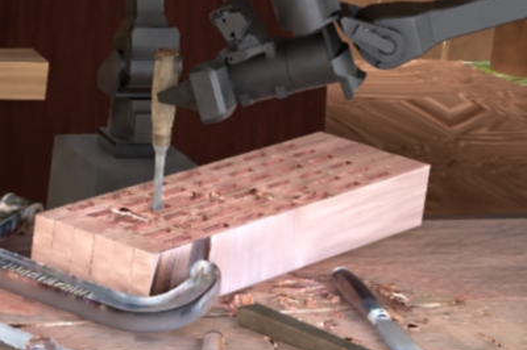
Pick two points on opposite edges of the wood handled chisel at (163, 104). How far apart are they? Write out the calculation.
Real span: about 18.3 cm
Endpoints: (158, 210), (167, 47)
Apparent span = sqrt((167 - 158)^2 + (210 - 47)^2) = 163 px
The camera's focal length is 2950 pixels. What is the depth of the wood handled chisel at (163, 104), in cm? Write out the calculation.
Distance from the camera = focal length * real span / apparent span = 2950 * 18.3 / 163 = 331.2 cm
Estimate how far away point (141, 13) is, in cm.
361.5
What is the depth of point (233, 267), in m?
3.206
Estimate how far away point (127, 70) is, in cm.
360.2
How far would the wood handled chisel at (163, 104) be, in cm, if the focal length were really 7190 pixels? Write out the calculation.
Distance from the camera = focal length * real span / apparent span = 7190 * 18.3 / 163 = 807.2 cm
